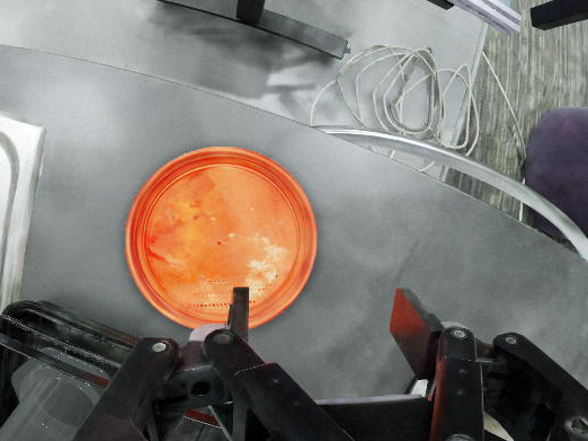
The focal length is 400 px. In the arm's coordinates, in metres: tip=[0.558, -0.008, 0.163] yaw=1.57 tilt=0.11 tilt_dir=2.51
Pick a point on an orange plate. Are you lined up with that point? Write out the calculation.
Orange plate: at (197, 226)
Going straight down, the gripper lands at: (273, 226)
Offset right in the image ~ -0.063 m
Offset up in the image ~ 0.001 m
Image right, in the arm's axes = (cos(yaw), sin(yaw)) = (cos(1.57), sin(1.57)) = (0.001, 1.000)
Image up, in the arm's axes = (-sin(yaw), cos(yaw)) = (-1.000, 0.001)
Move = offset right * image right + offset up * image up = -0.063 * (0.001, 1.000) + 0.001 * (-1.000, 0.001) = (-0.001, -0.063) m
Target = tip + move = (0.558, -0.008) + (-0.001, -0.063) = (0.557, -0.071) m
Length of the move = sqrt((-0.001)**2 + (-0.063)**2) = 0.063 m
Lined up (within 0.02 m)? 0.063 >= 0.02, so no
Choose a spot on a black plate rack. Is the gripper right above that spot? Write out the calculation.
Black plate rack: at (58, 365)
Going straight down, the gripper lands at: (273, 226)
Offset right in the image ~ -0.146 m
Offset up in the image ~ -0.063 m
Image right, in the arm's axes = (cos(yaw), sin(yaw)) = (cos(1.57), sin(1.57)) = (0.001, 1.000)
Image up, in the arm's axes = (-sin(yaw), cos(yaw)) = (-1.000, 0.001)
Move = offset right * image right + offset up * image up = -0.146 * (0.001, 1.000) + (-0.063) * (-1.000, 0.001) = (0.063, -0.146) m
Target = tip + move = (0.558, -0.008) + (0.063, -0.146) = (0.621, -0.154) m
Length of the move = sqrt(0.063**2 + (-0.146)**2) = 0.159 m
Lined up (within 0.02 m)? 0.159 >= 0.02, so no
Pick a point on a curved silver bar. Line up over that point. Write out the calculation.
Curved silver bar: at (532, 196)
Going straight down, the gripper lands at: (273, 226)
Offset right in the image ~ 0.351 m
Offset up in the image ~ 0.029 m
Image right, in the arm's axes = (cos(yaw), sin(yaw)) = (cos(1.57), sin(1.57)) = (0.001, 1.000)
Image up, in the arm's axes = (-sin(yaw), cos(yaw)) = (-1.000, 0.001)
Move = offset right * image right + offset up * image up = 0.351 * (0.001, 1.000) + 0.029 * (-1.000, 0.001) = (-0.029, 0.351) m
Target = tip + move = (0.558, -0.008) + (-0.029, 0.351) = (0.529, 0.343) m
Length of the move = sqrt((-0.029)**2 + 0.351**2) = 0.352 m
Lined up before moving (within 0.02 m)? 0.352 >= 0.02, so no
